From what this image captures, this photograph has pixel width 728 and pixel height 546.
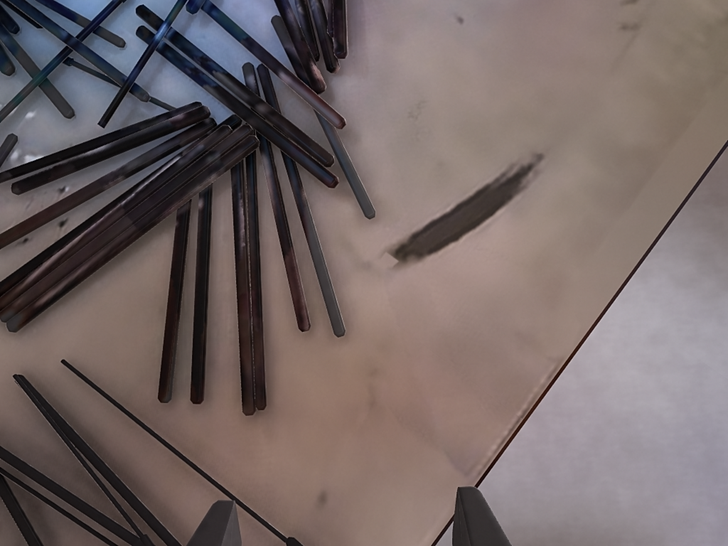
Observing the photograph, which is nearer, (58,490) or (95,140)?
(58,490)

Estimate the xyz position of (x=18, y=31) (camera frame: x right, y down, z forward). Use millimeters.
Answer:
(-124, -87, 282)

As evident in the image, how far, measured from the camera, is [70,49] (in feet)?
0.89

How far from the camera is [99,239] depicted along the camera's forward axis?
26.0 cm

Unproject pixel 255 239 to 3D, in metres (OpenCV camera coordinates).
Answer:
(-0.035, -0.011, 0.254)

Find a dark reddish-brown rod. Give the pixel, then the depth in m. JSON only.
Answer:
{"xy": [247, 368], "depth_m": 0.248}

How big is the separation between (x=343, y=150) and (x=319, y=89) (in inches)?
0.83

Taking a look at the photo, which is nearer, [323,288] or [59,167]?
[323,288]

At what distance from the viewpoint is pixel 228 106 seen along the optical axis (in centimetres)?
25.9

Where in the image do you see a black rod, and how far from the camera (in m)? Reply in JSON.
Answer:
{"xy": [163, 532], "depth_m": 0.240}

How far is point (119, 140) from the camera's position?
10.42 inches

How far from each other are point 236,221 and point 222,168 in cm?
1.7

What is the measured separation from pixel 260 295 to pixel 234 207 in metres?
0.03

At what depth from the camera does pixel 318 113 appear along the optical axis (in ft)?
0.84

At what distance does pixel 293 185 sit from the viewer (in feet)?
0.83

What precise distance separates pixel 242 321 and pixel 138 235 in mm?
46

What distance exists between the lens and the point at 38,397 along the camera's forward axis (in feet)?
0.84

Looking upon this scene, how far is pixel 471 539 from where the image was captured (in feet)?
0.36
